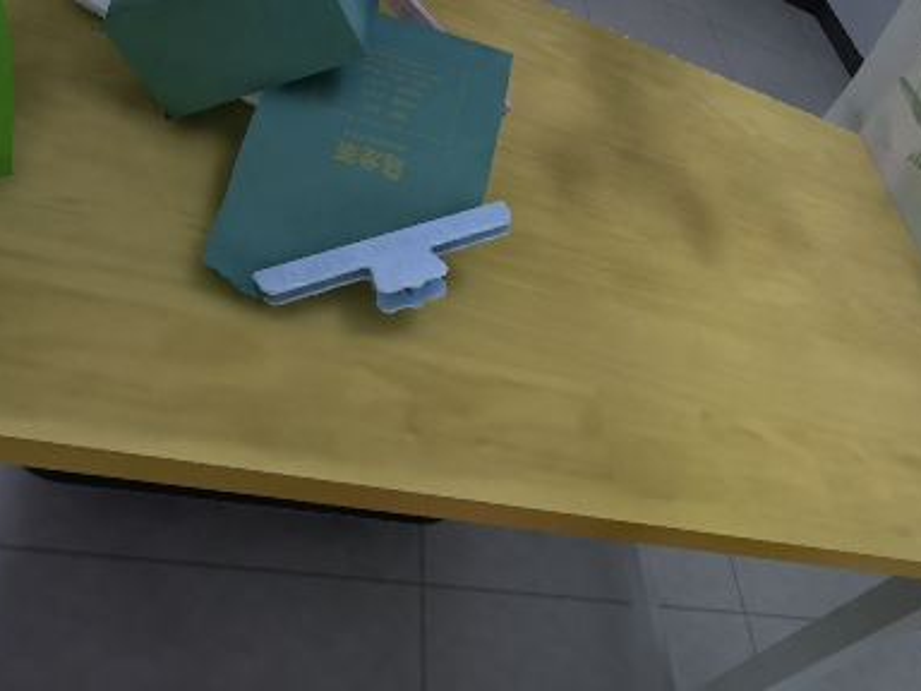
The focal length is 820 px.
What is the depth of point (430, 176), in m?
0.50
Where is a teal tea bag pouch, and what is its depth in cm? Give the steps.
Pixel: (363, 145)
Edges: (247, 130), (476, 206)
Span in the image = sqrt((476 - 247)**2 + (206 - 130)**2) = 241 px
Actual span ~ 13.8 cm
Depth = focal length * actual span / span in the image = 820 * 13.8 / 241 = 47.0 cm
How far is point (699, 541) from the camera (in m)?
0.51
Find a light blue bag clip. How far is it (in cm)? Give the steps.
Pixel: (416, 274)
Edges: (379, 236), (400, 309)
Span in the image = sqrt((400 - 379)**2 + (309 - 236)**2) = 76 px
Actual span ~ 4.5 cm
Depth = focal length * actual span / span in the image = 820 * 4.5 / 76 = 48.6 cm
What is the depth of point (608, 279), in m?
0.61
